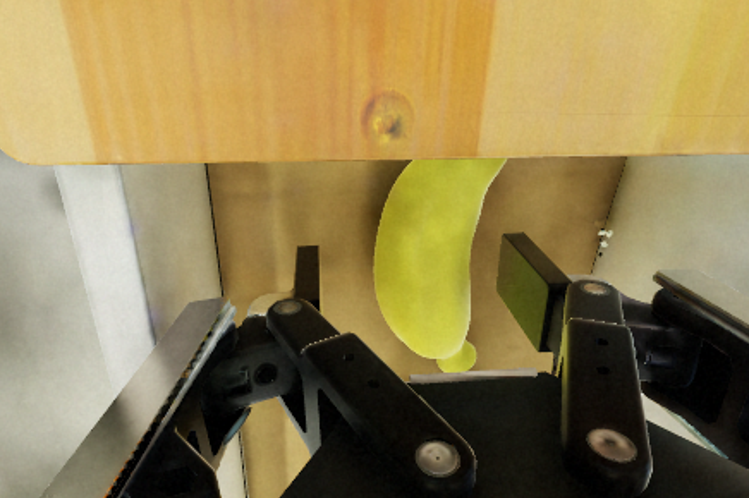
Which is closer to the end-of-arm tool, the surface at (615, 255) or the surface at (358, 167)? The surface at (358, 167)
